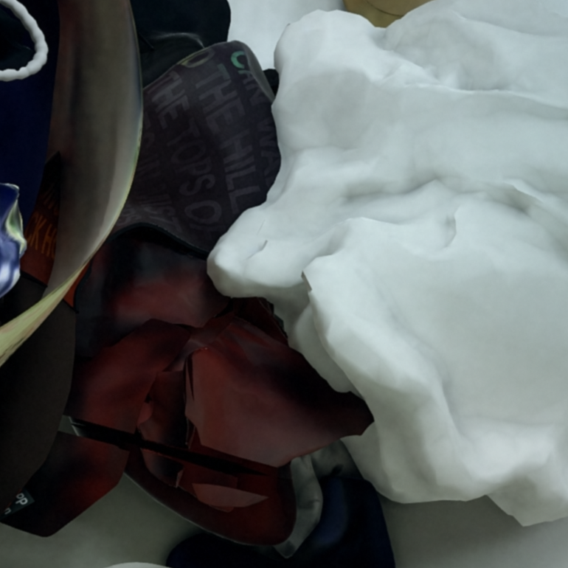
Say the depth of the spot at (526, 94). (in millimetres)

~735 mm

How far off is the spot at (176, 248) from whoever took this picture, in millimetres?

~792 mm

What's the depth of the spot at (229, 142) in this frame, in millimetres?

~787 mm

Measure the spot at (436, 120) to the spot at (127, 58), straight line. (in millimetres)

~245 mm

